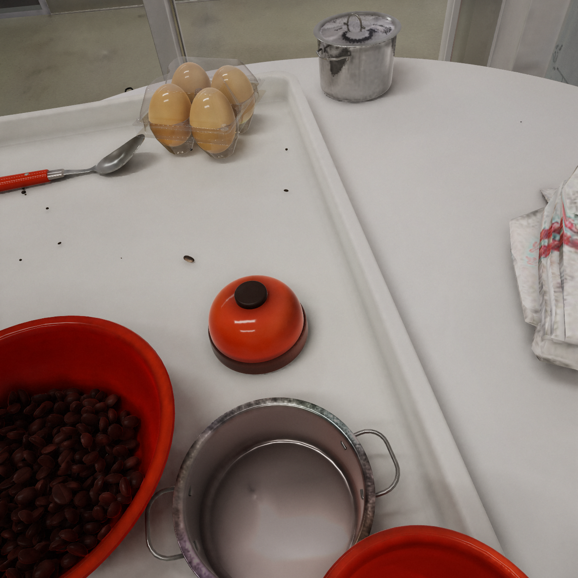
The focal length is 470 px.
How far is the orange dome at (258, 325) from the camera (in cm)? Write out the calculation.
True span: about 6.7 cm
Edges: (258, 275), (258, 374)
Span in pixels = 374 - 275 = 99 px
Depth = focal length * true span / span in pixels = 470 * 6.7 / 99 = 31.8 cm
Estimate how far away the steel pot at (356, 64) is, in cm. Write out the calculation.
True span: about 8.6 cm
Edges: (319, 71), (393, 67)
Span in pixels = sqrt((393 - 319)^2 + (71 - 67)^2) = 74 px
Depth = focal length * true span / span in pixels = 470 * 8.6 / 74 = 54.6 cm
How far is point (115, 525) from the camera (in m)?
0.210
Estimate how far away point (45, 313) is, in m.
0.372
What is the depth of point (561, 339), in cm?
27.1
